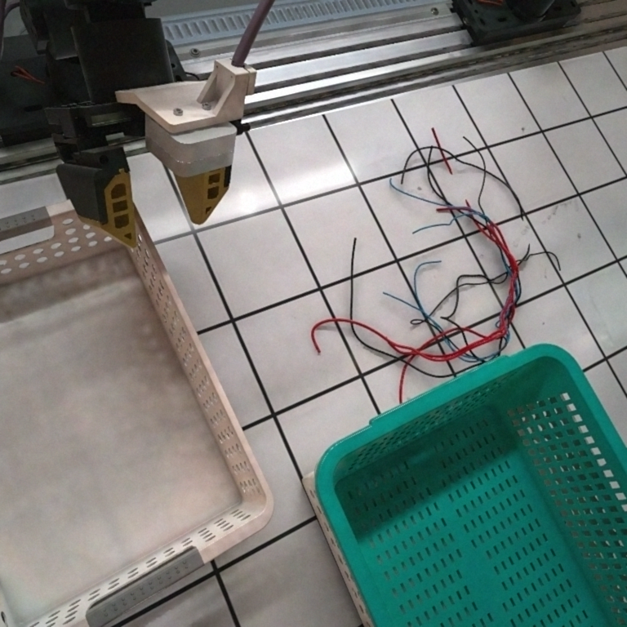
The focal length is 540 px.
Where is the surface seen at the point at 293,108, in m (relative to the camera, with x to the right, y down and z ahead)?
(-0.024, -0.247, 0.657)

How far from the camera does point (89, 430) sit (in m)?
0.463

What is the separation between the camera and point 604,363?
646 millimetres

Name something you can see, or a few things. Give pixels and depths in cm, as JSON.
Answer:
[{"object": "green basket", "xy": [381, 442], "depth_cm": 44.5}]

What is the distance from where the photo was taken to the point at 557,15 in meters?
0.783

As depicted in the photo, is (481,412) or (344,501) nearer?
(344,501)

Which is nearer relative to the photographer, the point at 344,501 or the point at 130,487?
the point at 130,487

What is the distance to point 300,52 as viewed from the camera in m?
0.663

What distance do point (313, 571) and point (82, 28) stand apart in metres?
0.453

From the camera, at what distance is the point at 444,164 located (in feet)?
2.202

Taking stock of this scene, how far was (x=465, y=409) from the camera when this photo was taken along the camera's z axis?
52.7cm

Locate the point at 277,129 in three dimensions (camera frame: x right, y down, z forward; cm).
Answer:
(-4.1, -20.9, 61.7)

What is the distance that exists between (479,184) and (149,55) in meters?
0.455

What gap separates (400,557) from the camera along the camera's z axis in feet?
1.634

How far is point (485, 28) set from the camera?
2.399 feet

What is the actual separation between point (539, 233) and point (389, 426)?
0.388m

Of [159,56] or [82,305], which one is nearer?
[159,56]

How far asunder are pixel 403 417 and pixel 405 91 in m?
0.486
